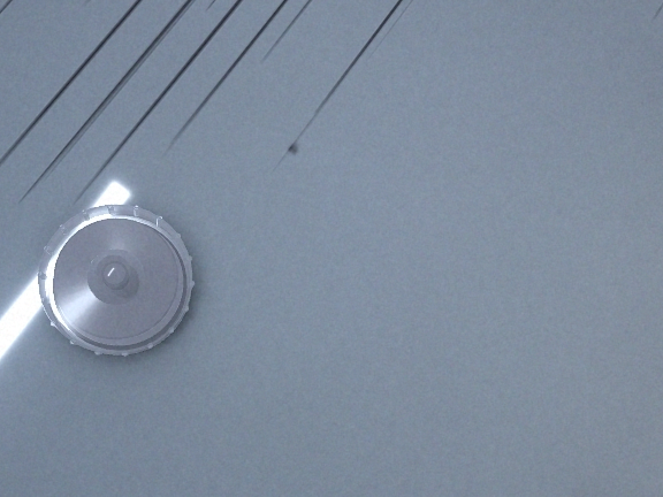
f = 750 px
What distance is the translucent round cap located at column 143, row 267 from the camera at? No need to be exact.
6 in
What's the depth of pixel column 554, row 30 in this frame? No need to be exact.
8 in
How far into the scene is pixel column 233, row 375, counting from the camera? No need to be exact.
6 in
What's the distance from my viewpoint to pixel column 324, row 121? No need to be exact.
7 in
How far into the scene is pixel column 230, row 407, counting from the camera? No need to be exact.
6 in
Compute the depth of pixel column 67, row 1 in camera coordinates. No need to be exact.
7 in
